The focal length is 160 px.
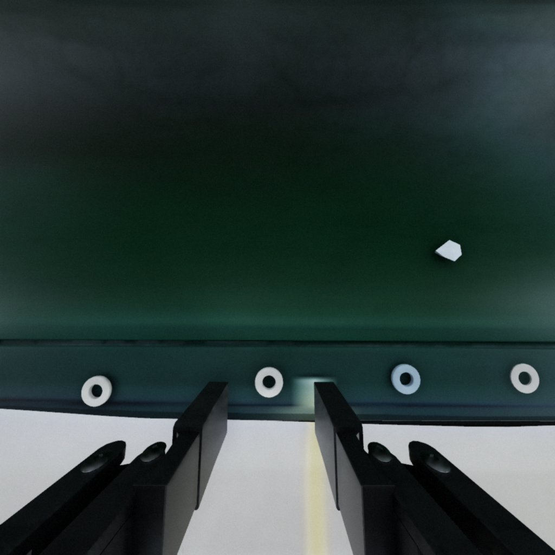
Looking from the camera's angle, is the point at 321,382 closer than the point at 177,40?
Yes

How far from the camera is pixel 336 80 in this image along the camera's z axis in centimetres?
11.0

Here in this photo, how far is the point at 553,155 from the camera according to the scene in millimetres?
105

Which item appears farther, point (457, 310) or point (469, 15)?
point (469, 15)

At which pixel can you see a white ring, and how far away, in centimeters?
(261, 391), 8.0 centimeters

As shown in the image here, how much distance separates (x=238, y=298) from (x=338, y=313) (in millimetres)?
59

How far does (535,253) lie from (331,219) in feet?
0.411

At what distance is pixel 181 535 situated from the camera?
32 mm

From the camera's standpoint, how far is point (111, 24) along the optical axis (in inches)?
4.48

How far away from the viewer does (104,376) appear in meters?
0.082

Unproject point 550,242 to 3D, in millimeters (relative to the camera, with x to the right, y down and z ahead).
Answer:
(167, -21, 99)

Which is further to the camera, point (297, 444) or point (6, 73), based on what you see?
point (6, 73)

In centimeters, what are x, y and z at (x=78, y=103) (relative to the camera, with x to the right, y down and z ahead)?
(-13.2, -11.6, 10.7)

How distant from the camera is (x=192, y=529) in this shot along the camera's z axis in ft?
0.247

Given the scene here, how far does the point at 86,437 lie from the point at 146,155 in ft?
0.517

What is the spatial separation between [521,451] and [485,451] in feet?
0.056

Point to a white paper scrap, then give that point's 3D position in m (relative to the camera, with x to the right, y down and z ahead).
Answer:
(455, 251), at (0.102, -0.015, 0.093)

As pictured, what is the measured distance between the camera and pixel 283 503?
0.076m

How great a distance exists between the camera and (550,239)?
0.099 metres
